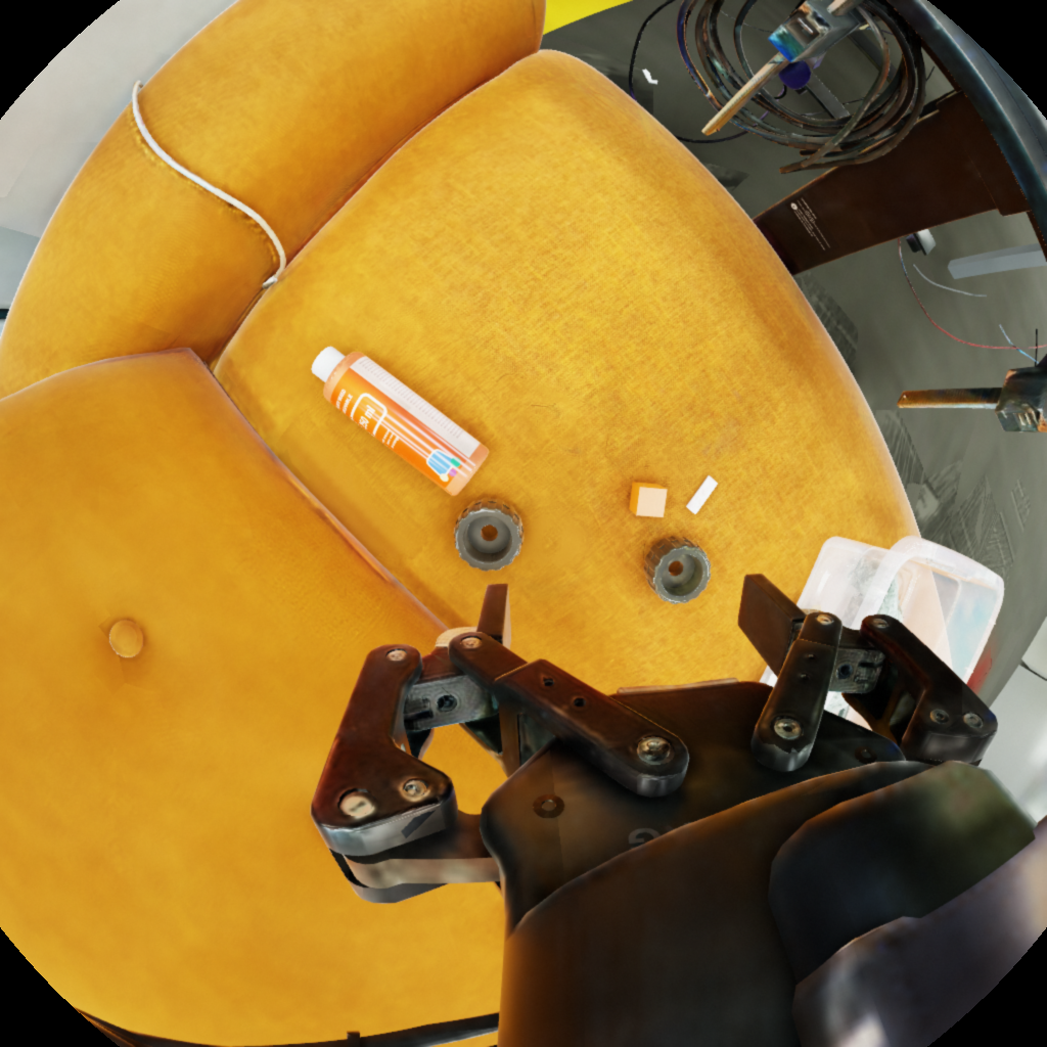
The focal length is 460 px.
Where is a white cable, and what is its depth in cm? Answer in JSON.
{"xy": [222, 193], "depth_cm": 22.9}
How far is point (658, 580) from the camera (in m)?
0.40
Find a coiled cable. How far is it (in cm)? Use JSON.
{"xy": [810, 160], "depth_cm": 21.3}
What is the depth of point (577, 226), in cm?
33.9
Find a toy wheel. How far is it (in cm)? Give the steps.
Position in the image: (472, 517)
Endpoints: (488, 498), (488, 570)
Size in the image = 570 - 498 = 72 px
Physical size ≈ 6.2 cm
Distance = focal length * physical size / size in the image = 460 * 6.2 / 72 = 39.6 cm
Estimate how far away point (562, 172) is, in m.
0.32
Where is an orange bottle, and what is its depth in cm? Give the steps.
Position in the image: (430, 438)
Endpoints: (385, 445), (422, 397)
Size in the image = sqrt((422 - 385)^2 + (445 - 397)^2) = 61 px
Physical size ≈ 4.8 cm
Distance = focal length * physical size / size in the image = 460 * 4.8 / 61 = 36.2 cm
